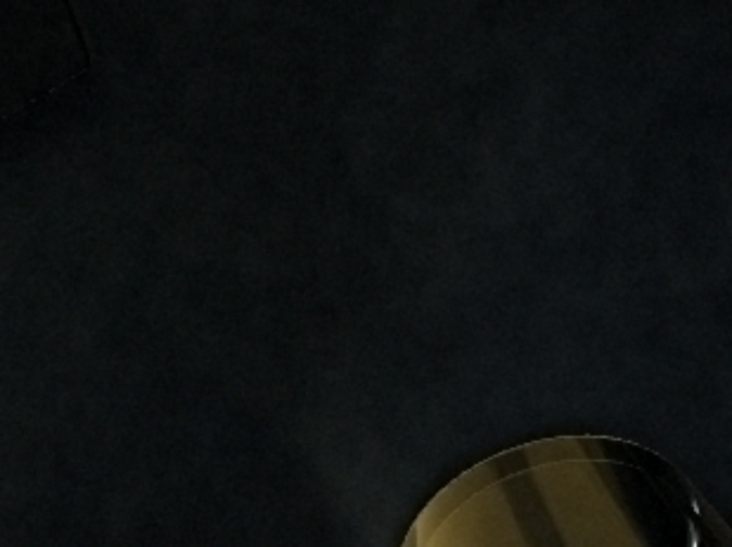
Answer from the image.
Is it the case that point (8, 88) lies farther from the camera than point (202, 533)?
No
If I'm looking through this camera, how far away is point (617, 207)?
~11.7 centimeters
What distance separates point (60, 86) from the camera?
~10.3 centimeters
